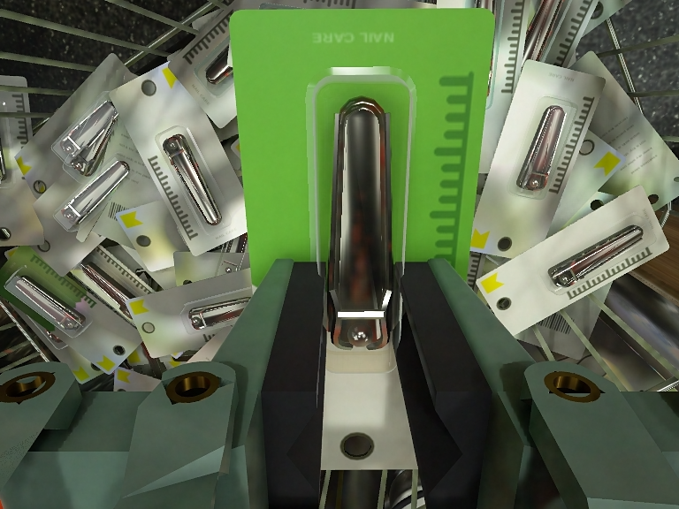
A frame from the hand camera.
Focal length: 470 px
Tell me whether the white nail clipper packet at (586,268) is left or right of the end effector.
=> right
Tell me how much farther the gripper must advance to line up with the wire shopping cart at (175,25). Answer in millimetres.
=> 248 mm
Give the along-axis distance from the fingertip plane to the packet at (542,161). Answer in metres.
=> 0.183 m
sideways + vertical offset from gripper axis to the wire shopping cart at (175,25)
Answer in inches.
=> 4.6 in left; 3.4 in up
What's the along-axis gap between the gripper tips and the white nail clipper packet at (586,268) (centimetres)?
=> 18.1 cm
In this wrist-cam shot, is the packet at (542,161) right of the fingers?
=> yes
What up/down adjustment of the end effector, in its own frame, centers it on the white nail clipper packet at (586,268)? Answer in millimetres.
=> 62 mm down
